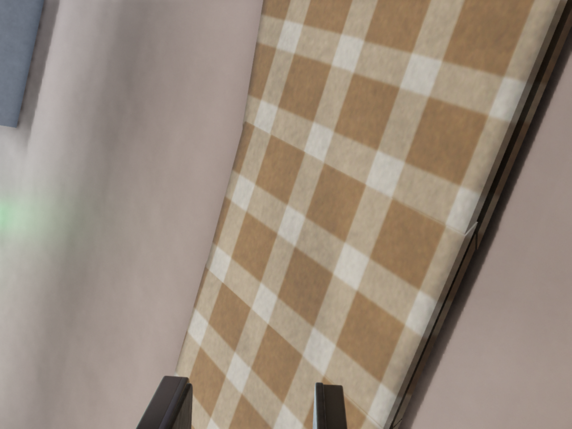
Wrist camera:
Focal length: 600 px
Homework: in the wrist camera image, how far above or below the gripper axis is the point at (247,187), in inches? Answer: Up by 2.0 inches
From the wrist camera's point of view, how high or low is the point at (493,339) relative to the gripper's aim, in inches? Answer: Up by 0.2 inches
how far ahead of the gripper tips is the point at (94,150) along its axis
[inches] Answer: 11.7 inches
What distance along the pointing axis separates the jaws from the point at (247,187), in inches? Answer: 5.7 inches
